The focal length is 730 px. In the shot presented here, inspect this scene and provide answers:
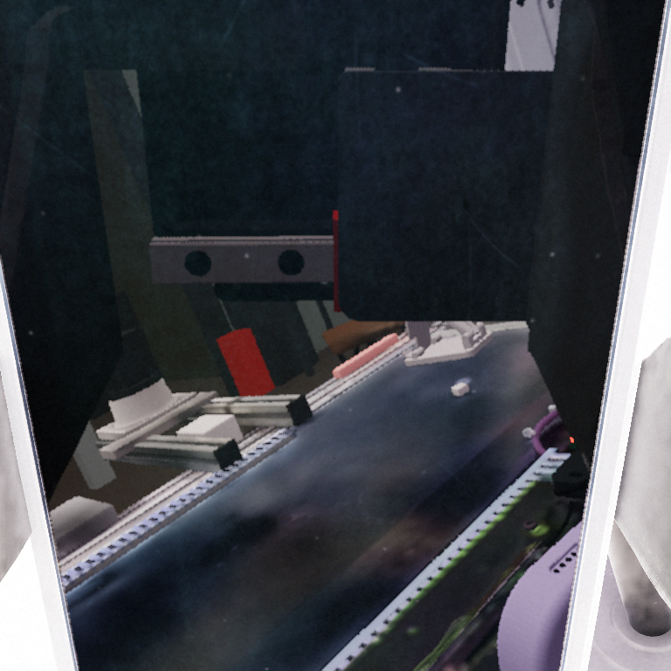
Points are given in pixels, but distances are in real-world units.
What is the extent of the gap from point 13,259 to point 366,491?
0.162 ft

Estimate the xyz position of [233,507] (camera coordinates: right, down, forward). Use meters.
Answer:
(-0.013, 0.022, 0.093)

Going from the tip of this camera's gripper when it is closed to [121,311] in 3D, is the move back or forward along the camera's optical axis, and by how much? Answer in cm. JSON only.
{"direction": "back", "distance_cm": 1.7}

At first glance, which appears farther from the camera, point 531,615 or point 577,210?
point 531,615

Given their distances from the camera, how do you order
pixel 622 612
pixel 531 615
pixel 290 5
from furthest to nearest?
1. pixel 622 612
2. pixel 531 615
3. pixel 290 5

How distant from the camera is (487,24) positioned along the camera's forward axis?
7.1 centimetres

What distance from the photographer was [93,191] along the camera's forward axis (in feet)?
0.254

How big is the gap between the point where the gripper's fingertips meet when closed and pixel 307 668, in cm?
4.2

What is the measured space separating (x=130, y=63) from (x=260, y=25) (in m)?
0.013

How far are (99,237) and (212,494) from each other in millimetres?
35

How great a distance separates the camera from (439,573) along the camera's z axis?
9.8cm

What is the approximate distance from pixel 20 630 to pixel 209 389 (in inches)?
16.01

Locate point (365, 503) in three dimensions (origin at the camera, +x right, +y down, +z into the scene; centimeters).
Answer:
(0.4, 2.1, 9.3)

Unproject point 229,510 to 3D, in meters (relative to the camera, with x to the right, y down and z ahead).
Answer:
(-0.013, 0.022, 0.093)

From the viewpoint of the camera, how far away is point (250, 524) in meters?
0.094

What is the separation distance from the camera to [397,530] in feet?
0.311

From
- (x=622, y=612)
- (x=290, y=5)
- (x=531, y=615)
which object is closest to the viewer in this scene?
(x=290, y=5)

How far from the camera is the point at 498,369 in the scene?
3.38 inches

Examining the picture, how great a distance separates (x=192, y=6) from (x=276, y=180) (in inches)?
0.72

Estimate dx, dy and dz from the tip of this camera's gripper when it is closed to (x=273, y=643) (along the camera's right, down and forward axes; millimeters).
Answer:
(-7, 37, 3)

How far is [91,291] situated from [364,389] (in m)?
0.033

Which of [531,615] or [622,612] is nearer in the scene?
[531,615]

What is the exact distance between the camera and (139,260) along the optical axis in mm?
80

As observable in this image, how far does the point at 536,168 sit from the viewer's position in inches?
3.02

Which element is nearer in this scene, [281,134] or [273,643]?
[281,134]

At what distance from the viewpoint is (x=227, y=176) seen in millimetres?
77

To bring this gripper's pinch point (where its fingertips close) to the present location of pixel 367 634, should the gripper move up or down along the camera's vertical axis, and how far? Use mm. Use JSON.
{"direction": "down", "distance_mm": 36}
